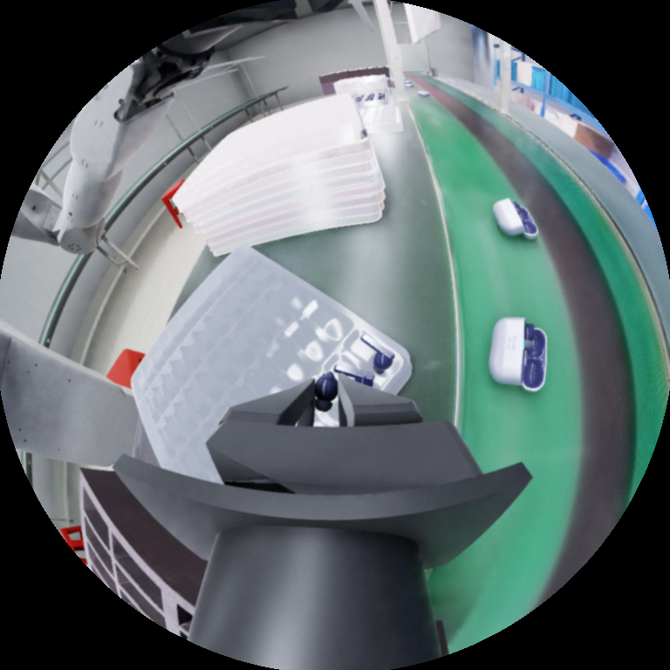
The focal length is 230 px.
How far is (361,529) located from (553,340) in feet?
0.814

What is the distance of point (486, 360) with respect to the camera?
17.5 centimetres

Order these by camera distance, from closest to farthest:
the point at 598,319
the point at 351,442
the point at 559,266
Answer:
the point at 351,442, the point at 598,319, the point at 559,266

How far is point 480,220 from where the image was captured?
0.239 m

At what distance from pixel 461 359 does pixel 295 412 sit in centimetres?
16.0

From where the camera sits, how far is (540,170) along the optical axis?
265 millimetres

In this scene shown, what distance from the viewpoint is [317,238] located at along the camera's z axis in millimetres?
277

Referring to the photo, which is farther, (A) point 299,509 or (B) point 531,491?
(B) point 531,491

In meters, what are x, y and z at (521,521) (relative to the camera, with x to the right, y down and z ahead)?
(0.157, 0.157, 0.106)

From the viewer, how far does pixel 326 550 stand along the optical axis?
0.096 ft

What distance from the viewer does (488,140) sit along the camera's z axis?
1.110ft

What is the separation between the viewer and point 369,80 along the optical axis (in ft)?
2.032

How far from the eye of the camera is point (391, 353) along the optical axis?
0.562ft

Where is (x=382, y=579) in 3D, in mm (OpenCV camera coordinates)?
(9, 44, 25)

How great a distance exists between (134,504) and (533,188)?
758 millimetres

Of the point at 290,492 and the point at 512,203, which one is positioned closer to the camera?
the point at 290,492

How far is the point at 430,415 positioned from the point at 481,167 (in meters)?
0.432
